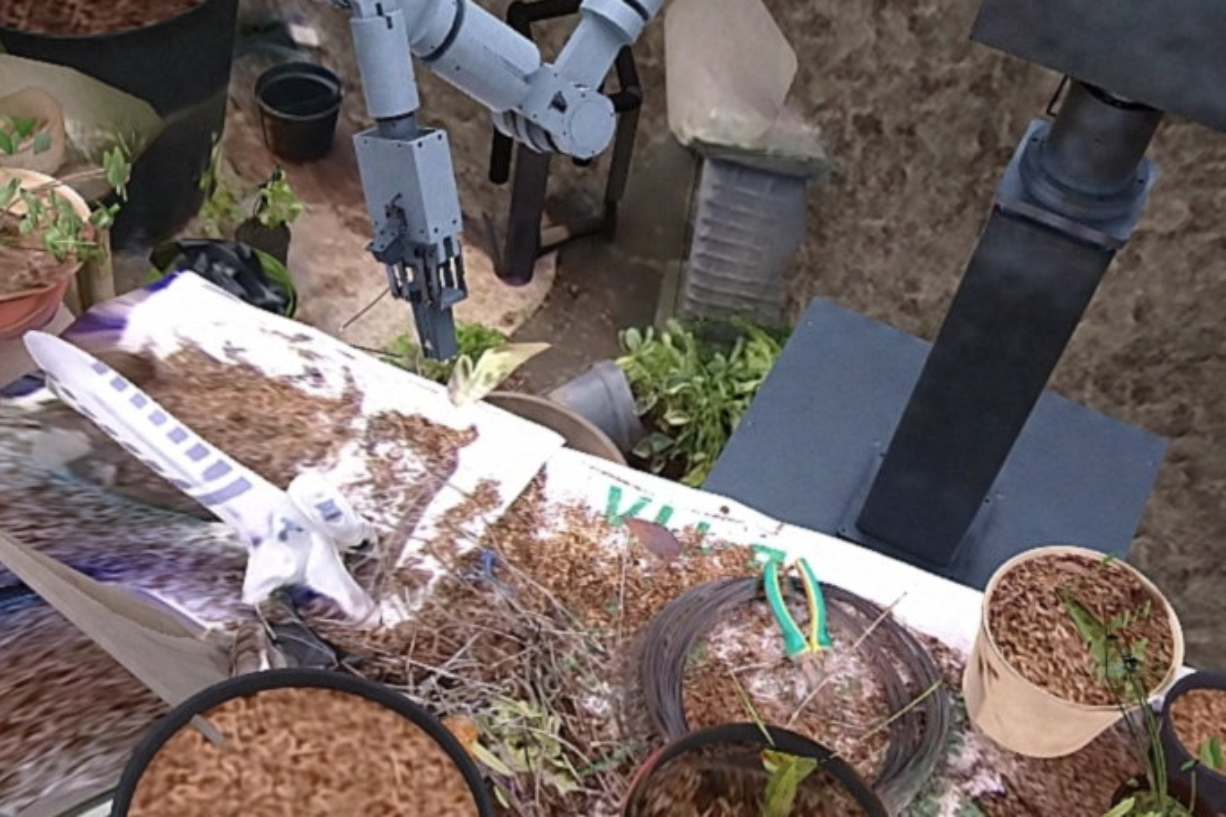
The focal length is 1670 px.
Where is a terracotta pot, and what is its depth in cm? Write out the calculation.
Location: (22, 270)
Opposite edges: (4, 340), (14, 169)
Span in the image = √((14 - 4)² + (340 - 169)²) = 171 px
Actual span ≈ 19.8 cm
Depth = focal length × actual span / span in the image = 1670 × 19.8 / 171 = 193.4 cm
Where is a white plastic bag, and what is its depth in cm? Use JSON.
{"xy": [316, 570], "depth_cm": 166.9}
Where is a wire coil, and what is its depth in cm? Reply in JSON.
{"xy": [666, 701], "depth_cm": 164.6}
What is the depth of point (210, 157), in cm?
309.6
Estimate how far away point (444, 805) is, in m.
1.333
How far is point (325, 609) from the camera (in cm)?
166.5
